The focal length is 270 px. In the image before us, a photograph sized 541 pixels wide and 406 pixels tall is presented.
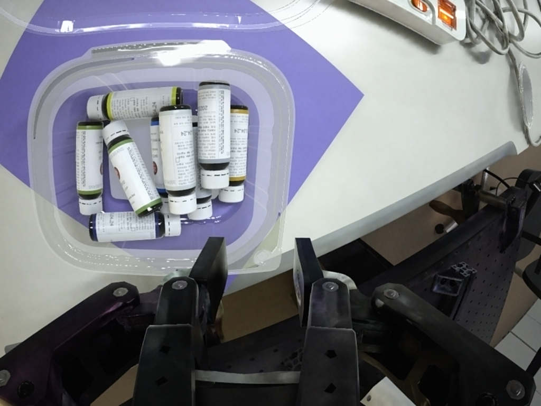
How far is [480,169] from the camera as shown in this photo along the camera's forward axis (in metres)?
0.328

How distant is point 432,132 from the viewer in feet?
0.892

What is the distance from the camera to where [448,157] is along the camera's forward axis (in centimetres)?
28.8

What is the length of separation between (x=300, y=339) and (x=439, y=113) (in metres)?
0.320

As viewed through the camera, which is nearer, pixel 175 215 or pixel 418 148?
pixel 175 215

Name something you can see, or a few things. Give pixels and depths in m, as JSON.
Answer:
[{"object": "green banded bottle", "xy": [149, 203], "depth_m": 0.184}, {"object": "navy banded bottle", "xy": [121, 229], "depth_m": 0.187}, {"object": "yellow banded bottle", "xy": [118, 101], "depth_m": 0.169}, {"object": "tangled cables", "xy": [501, 21], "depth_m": 0.222}]

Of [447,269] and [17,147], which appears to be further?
[447,269]

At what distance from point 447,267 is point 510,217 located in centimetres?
14.7

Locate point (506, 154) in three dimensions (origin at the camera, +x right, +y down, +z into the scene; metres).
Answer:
(0.428, -0.087, 0.340)

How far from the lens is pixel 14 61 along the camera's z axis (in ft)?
0.476

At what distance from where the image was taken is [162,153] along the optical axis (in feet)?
0.574

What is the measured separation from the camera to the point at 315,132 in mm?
239

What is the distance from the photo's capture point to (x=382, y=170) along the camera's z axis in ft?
0.883

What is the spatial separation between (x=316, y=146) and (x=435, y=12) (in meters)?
0.202

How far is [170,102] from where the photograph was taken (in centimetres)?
17.9

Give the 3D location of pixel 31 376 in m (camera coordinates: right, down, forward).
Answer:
(-0.056, 0.040, 0.034)

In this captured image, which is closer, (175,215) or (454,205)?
(175,215)

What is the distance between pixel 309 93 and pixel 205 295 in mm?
201
